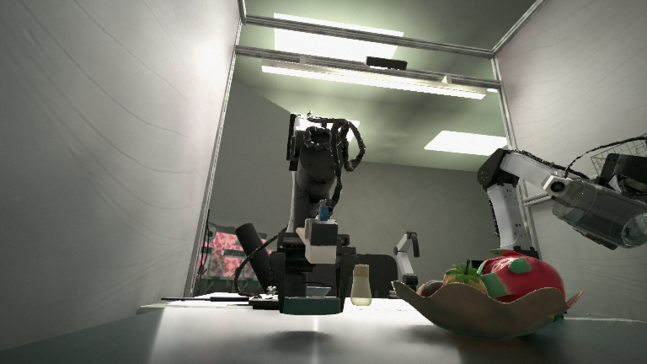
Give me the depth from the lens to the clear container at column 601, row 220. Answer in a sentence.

The clear container at column 601, row 220 appears at a camera distance of 41.5 cm.

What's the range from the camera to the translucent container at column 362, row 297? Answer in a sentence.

The translucent container at column 362, row 297 lies at roughly 79.4 cm from the camera.

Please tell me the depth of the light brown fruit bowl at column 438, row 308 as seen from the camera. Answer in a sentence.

In this image, the depth of the light brown fruit bowl at column 438, row 308 is roughly 37.3 cm.

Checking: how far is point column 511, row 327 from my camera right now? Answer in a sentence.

The distance from the camera to point column 511, row 327 is 34.6 cm.

